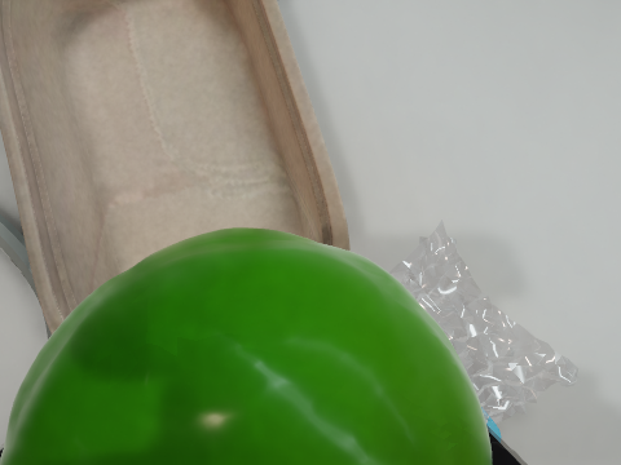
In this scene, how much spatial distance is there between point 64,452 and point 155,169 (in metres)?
0.186

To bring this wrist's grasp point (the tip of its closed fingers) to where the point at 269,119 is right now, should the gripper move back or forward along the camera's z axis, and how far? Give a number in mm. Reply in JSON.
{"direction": "forward", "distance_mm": 131}

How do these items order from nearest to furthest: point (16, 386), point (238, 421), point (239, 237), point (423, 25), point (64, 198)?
point (238, 421), point (239, 237), point (64, 198), point (16, 386), point (423, 25)

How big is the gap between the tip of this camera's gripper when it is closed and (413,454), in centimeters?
4.7

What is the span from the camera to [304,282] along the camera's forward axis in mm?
78

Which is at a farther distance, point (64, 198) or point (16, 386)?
point (16, 386)

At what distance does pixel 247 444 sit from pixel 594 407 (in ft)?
0.690

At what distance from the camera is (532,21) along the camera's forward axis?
25.2 cm

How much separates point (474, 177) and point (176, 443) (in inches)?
8.02

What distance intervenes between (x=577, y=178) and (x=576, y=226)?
0.071 feet

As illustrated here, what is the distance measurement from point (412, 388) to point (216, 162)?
185 mm

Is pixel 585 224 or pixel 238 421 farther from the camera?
pixel 585 224

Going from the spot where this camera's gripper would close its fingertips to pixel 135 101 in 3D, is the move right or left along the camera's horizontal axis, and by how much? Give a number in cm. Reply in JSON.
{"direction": "left", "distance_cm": 6.9}

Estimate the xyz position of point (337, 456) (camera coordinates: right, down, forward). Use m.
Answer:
(0.003, 0.027, 0.065)

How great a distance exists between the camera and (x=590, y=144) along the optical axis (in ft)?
0.795

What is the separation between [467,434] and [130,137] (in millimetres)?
209

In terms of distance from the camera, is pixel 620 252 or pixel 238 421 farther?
pixel 620 252

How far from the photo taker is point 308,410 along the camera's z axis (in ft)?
0.217

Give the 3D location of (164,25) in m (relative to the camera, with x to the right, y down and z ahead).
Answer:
(-0.067, -0.096, 0.252)

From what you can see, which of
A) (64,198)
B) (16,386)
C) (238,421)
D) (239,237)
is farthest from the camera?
(16,386)

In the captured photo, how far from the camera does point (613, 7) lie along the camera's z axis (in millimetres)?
252

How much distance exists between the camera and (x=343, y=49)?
251 mm

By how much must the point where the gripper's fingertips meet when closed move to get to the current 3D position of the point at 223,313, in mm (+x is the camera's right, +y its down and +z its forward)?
(-1, -29, -37)

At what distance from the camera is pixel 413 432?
70mm

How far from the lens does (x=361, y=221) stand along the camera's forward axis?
0.784ft

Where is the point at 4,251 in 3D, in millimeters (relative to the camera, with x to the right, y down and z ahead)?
(-128, 8, 230)

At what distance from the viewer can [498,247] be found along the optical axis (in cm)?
23.6
